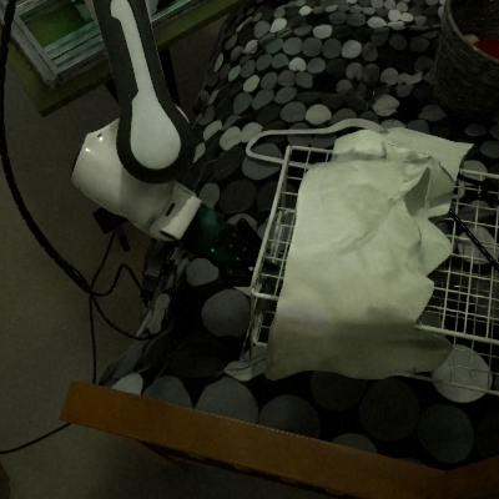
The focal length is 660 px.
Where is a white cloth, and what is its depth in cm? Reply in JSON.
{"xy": [354, 333], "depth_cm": 87.7}
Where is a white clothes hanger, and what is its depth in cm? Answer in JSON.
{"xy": [374, 125], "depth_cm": 136.0}
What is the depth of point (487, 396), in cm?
110.8
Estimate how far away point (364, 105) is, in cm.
139.9
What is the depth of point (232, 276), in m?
0.952
